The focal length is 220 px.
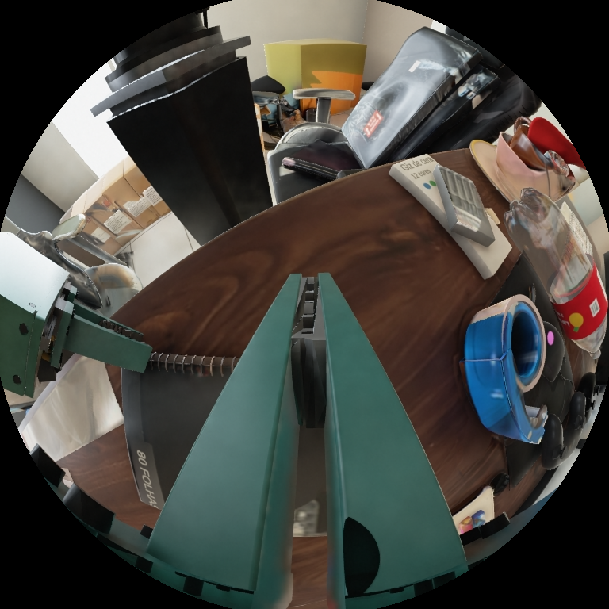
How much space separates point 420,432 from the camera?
149 millimetres

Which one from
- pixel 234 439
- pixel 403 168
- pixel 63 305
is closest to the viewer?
pixel 234 439

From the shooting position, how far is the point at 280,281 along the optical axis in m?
0.184

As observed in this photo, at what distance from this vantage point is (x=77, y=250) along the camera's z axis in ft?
2.863

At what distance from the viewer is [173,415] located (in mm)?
137

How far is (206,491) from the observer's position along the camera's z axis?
0.037 feet

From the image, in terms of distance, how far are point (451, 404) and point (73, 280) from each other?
3.057ft

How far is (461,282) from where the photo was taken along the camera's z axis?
185mm

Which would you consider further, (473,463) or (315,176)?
(315,176)

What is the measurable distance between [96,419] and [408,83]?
3.381 feet

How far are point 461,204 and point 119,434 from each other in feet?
1.473

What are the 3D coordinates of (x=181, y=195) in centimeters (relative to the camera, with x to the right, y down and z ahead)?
(-17.8, -15.7, 24.8)

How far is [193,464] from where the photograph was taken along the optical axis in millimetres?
13

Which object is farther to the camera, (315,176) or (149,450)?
(315,176)

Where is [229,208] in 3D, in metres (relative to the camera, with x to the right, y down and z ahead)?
(-0.106, -0.136, 0.273)

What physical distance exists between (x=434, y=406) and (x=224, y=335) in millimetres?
197

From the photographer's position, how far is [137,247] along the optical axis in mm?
1181
